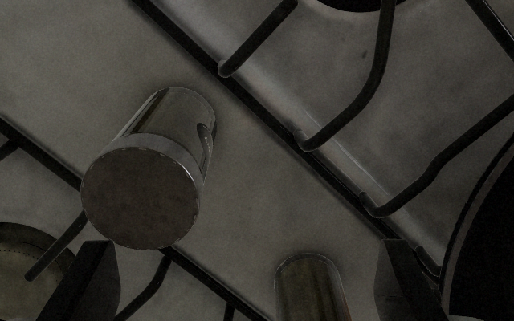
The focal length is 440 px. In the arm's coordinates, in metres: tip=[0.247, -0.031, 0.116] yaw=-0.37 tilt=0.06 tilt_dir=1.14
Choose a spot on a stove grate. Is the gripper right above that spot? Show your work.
Stove grate: pixel (386, 24)
Spot straight below the gripper: (251, 119)
Error right in the picture: about 0.062 m
Error up in the picture: about 0.055 m
Picture right, in the arm's axes = (cos(yaw), sin(yaw)) = (cos(-0.37), sin(-0.37)) = (0.932, -0.362)
Picture up, in the arm's axes = (-sin(yaw), cos(yaw)) = (0.362, 0.932)
Move = error right * picture right + error up * picture up = 0.062 * (0.932, -0.362) + 0.055 * (0.362, 0.932) = (0.078, 0.029) m
Target = tip + move = (0.247, -0.031) + (0.078, 0.029) = (0.325, -0.002) m
Distance to move = sqrt(0.078^2 + 0.029^2) = 0.083 m
Lined up (within 0.02 m)? 0.083 >= 0.02, so no
